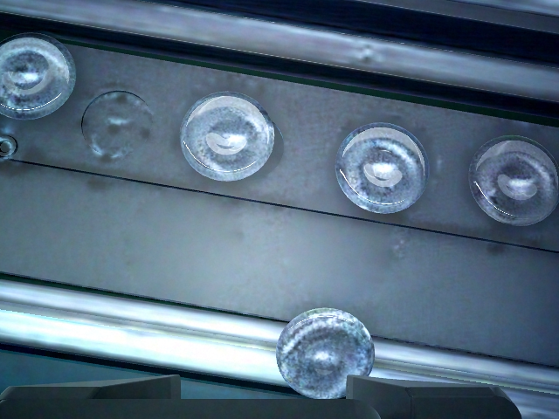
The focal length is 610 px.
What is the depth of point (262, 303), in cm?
23.9
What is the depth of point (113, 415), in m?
0.104
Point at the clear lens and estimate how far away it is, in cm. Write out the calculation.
Position in the image: (312, 352)
Opposite edges: (276, 353), (374, 353)
Apparent span = 374 - 276 = 98 px
Actual span ≈ 3.8 cm
Distance from the camera = focal length * actual span / apparent span = 610 * 3.8 / 98 = 23.7 cm
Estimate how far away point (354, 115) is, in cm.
25.7
